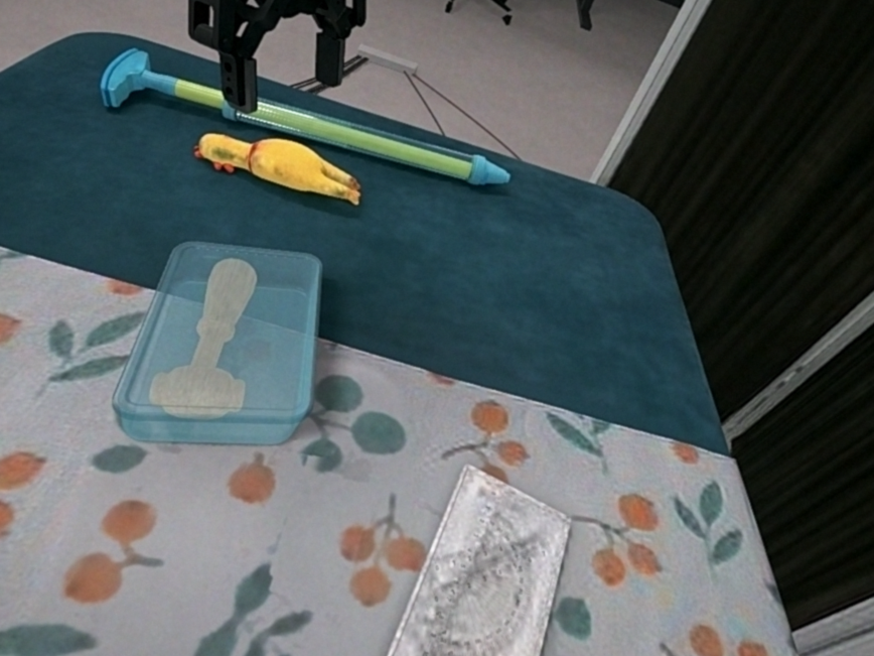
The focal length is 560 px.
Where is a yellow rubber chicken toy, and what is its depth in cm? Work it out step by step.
Position in the image: (312, 176)
Edge pixels: (199, 141), (356, 181)
Apparent size = sqrt((356 - 199)^2 + (181 - 141)^2) = 162 px
True size ≈ 14.3 cm
Distance from the camera = focal length * true size / apparent size = 560 * 14.3 / 162 = 49.4 cm
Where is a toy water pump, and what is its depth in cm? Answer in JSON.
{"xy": [276, 116], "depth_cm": 57.9}
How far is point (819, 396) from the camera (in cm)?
95.0
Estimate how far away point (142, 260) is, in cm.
42.7
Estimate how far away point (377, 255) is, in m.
0.511
